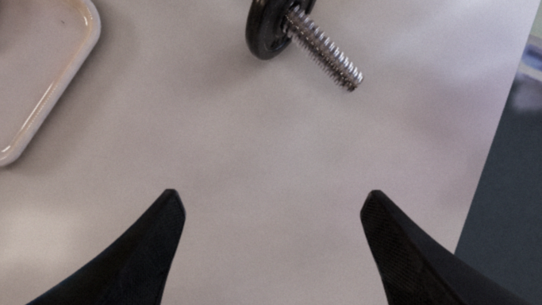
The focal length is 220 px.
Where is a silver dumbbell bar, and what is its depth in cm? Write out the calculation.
Position in the image: (308, 30)
Opposite edges: (284, 11), (357, 87)
Size in pixels = sqrt((357 - 284)^2 + (87 - 11)^2) = 105 px
Actual size: about 9.3 cm
Depth = focal length * actual size / size in pixels = 220 * 9.3 / 105 = 19.5 cm
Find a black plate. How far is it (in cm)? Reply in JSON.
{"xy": [272, 1], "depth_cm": 16.4}
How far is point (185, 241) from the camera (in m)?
0.258
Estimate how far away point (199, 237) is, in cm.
25.9
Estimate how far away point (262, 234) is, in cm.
26.8
